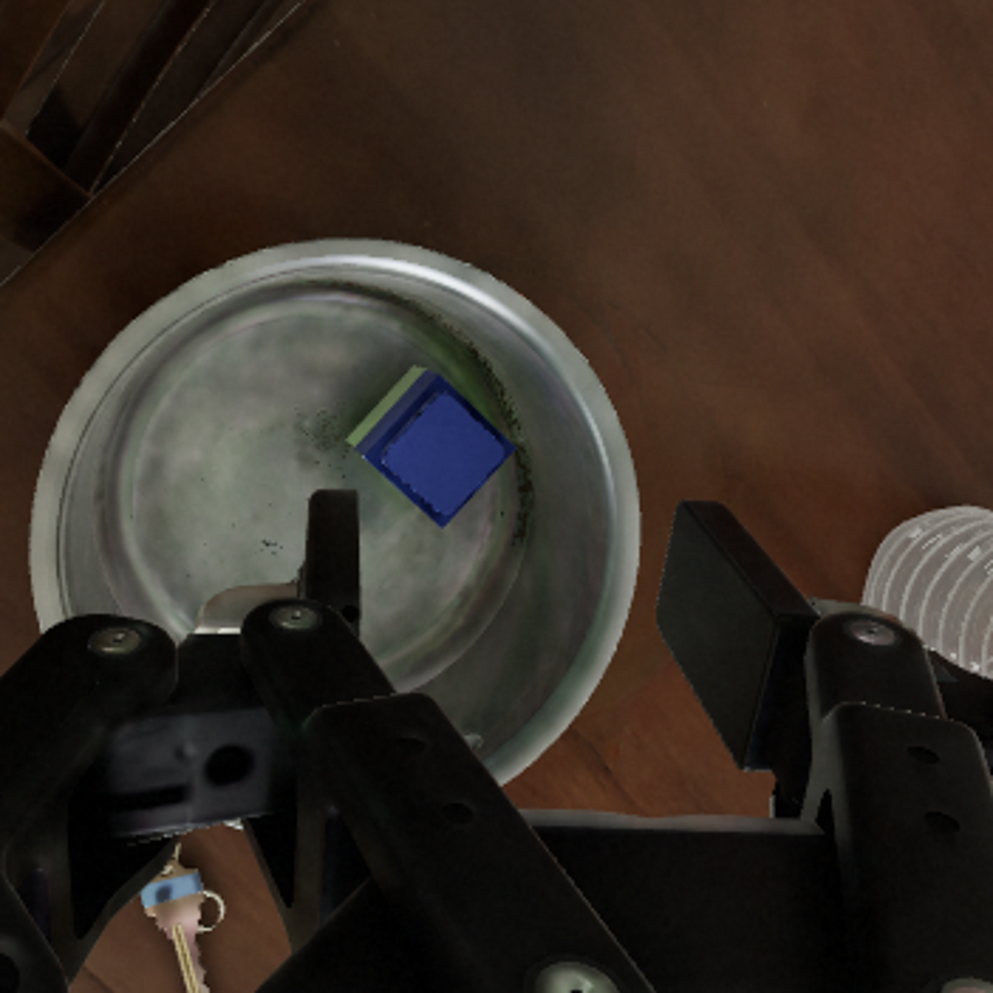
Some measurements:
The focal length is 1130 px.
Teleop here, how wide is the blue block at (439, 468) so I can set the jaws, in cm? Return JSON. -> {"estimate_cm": 3.4}
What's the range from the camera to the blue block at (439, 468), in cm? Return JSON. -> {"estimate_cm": 31.7}
